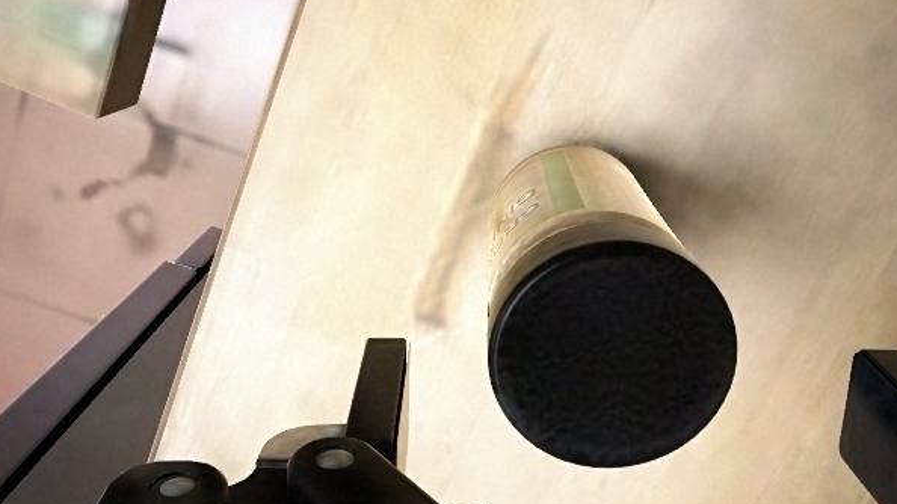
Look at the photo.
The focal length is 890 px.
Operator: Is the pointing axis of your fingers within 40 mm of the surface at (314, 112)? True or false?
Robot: false
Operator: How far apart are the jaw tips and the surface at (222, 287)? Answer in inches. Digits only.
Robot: 6.1
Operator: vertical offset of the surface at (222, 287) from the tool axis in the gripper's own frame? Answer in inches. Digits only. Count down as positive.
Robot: 1.0
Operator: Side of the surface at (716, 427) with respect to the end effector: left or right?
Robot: right
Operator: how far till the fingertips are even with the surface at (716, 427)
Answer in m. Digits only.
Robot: 0.108
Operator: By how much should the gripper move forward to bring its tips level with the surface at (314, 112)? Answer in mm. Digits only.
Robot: 112
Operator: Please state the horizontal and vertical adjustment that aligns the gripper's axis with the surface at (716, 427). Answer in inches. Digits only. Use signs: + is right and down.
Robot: 2.2, 2.9
